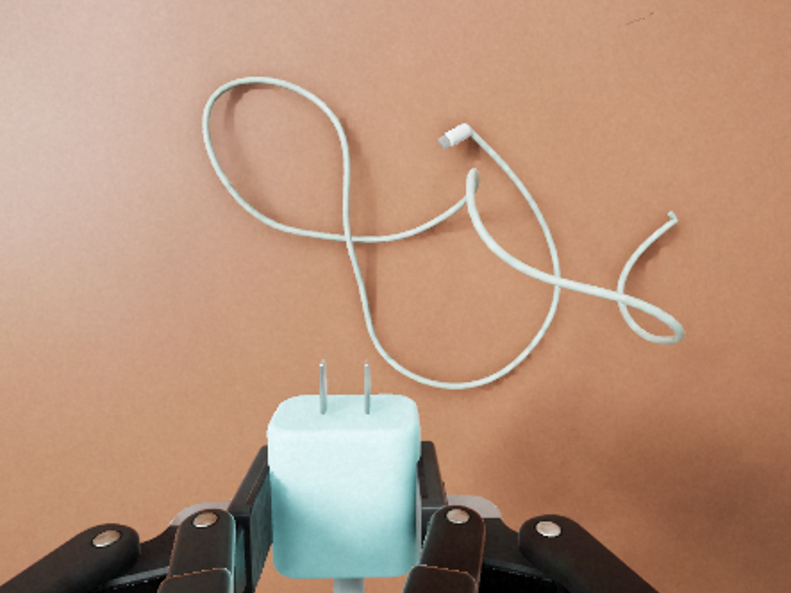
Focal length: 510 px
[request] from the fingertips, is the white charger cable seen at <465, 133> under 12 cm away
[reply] No
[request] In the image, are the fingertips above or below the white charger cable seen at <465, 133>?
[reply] Below
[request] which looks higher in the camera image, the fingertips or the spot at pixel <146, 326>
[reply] The spot at pixel <146, 326>
